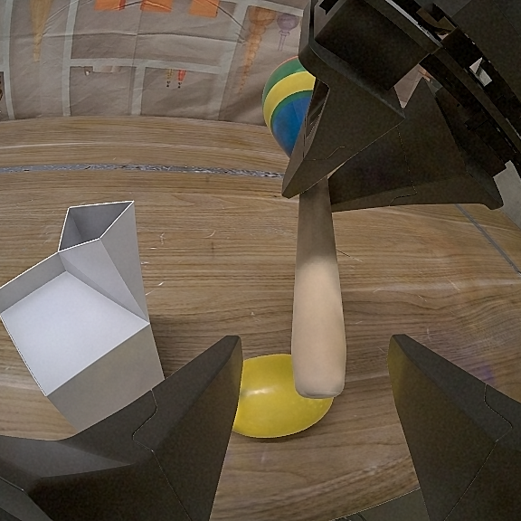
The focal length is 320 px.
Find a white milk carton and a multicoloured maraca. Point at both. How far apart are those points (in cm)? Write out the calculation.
White milk carton: pixel (88, 365), depth ≈ 13.6 cm
Multicoloured maraca: pixel (317, 336), depth ≈ 9.0 cm
Gap across the image ≈ 12.1 cm
Depth gap = 13.6 - 9.0 = 4.6 cm
Straight-line distance = √(gap across the image² + depth gap²) = √(12.1² + 4.6²) = 12.9 cm
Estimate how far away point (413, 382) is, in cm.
6.9
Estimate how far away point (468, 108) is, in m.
0.09
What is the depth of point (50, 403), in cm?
16.7
